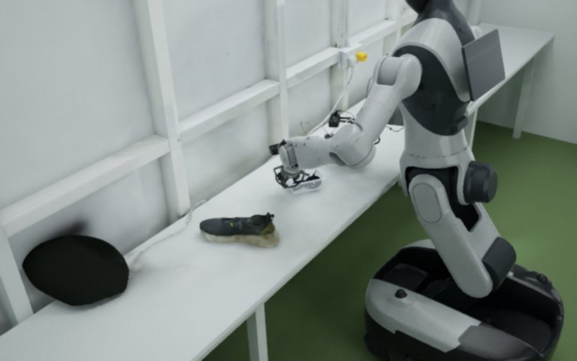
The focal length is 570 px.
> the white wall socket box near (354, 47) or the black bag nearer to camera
It's the black bag.
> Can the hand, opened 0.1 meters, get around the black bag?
no
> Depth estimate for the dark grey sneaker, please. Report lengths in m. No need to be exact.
I'd estimate 1.9 meters.
